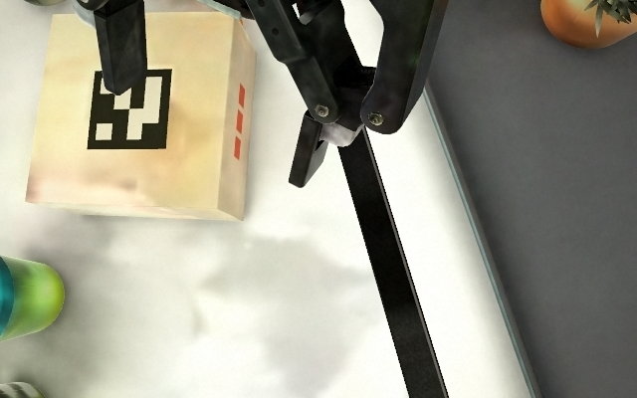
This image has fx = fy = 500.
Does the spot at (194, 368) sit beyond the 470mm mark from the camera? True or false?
False.
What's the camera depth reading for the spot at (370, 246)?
I'd estimate 1097mm.
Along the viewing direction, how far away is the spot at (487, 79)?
That's 352mm.
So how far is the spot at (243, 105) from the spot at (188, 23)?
~65mm
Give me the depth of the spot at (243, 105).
The camera is 356mm from the spot at (243, 105).
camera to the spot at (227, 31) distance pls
Around 327mm.
